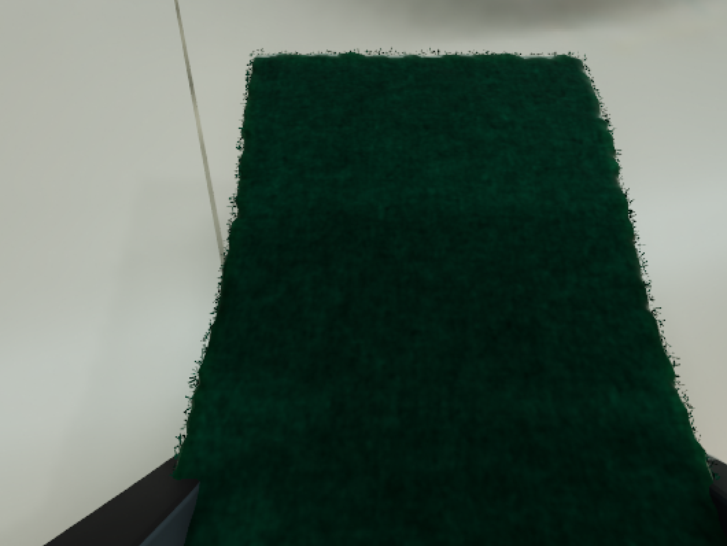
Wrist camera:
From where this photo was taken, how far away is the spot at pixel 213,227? 4.9 inches
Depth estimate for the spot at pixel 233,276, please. 2.9 inches
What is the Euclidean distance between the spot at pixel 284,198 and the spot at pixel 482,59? 2.0 inches
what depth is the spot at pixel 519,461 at 2.4 inches
